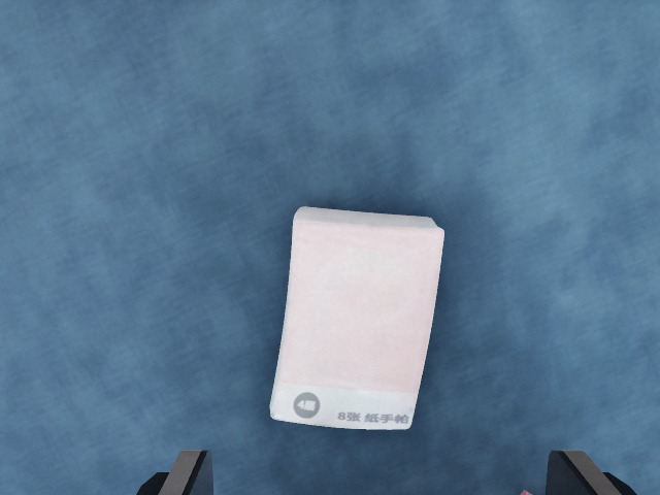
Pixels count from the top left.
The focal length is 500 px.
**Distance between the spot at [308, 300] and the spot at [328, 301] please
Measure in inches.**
0.3 inches

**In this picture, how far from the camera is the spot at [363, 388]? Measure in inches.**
7.0 inches

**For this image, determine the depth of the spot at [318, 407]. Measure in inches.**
7.0 inches

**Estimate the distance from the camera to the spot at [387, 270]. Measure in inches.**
6.7 inches

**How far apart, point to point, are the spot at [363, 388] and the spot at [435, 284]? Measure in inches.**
1.8 inches

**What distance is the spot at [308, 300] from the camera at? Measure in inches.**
6.8 inches

